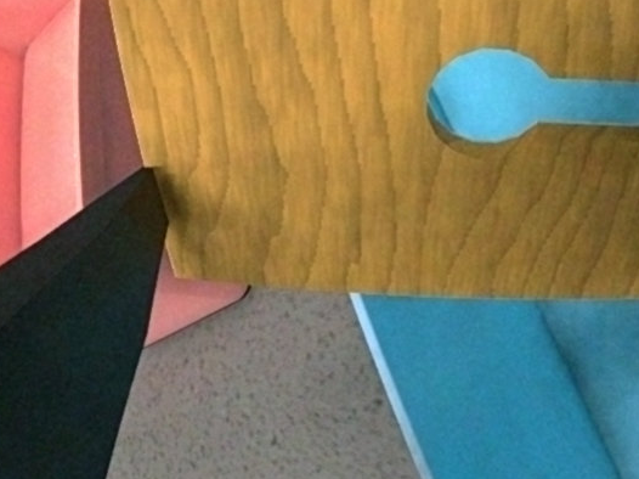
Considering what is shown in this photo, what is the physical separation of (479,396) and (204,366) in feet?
0.654

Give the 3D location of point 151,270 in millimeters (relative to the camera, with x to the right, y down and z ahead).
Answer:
(-22, 4, 84)

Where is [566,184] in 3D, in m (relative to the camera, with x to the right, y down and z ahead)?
(0.030, -0.006, 0.076)

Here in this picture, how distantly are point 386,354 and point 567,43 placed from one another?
4.02 inches

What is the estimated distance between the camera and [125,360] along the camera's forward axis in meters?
0.078

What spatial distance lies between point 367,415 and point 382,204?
0.208 m

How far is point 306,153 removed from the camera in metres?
0.079

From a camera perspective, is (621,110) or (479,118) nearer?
(621,110)

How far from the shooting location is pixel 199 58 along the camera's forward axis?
0.239ft

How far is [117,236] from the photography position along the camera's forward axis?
7.4 centimetres

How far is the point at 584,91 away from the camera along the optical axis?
0.230 m

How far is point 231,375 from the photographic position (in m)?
0.328

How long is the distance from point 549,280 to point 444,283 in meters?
0.015

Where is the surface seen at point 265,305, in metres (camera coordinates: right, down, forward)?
(-0.026, 0.032, 0.320)

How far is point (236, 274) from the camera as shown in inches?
3.79

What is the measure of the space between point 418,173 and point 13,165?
500mm

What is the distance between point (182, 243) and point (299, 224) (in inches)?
0.73

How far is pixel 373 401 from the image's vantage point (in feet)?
0.900

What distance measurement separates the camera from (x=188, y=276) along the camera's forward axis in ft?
0.323
